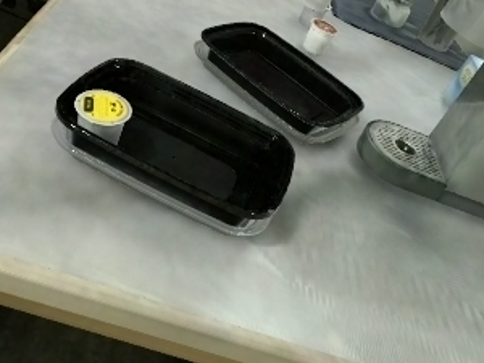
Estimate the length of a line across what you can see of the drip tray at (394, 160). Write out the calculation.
Real size ≈ 10.9 cm
Edges: (358, 140), (441, 172)
Size in pixels = √((441 - 358)² + (172 - 140)²) = 89 px
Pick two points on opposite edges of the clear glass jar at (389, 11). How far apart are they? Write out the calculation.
Real size ≈ 7.4 cm
Edges: (374, 3), (406, 20)
Size in pixels = √((406 - 374)² + (20 - 3)²) = 36 px
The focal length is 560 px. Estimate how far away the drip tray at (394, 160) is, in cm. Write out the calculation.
Depth = focal length · real size / size in pixels = 560 · 10.9 / 89 = 68.6 cm
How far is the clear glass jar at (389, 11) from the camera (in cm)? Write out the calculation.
Depth = focal length · real size / size in pixels = 560 · 7.4 / 36 = 115.1 cm
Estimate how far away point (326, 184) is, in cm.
63.9
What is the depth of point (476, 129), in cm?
65.2
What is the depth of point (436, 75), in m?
1.054
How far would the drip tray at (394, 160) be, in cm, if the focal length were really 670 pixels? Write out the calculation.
Depth = focal length · real size / size in pixels = 670 · 10.9 / 89 = 82.1 cm
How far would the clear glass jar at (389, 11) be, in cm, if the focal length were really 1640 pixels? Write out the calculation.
Depth = focal length · real size / size in pixels = 1640 · 7.4 / 36 = 337.1 cm
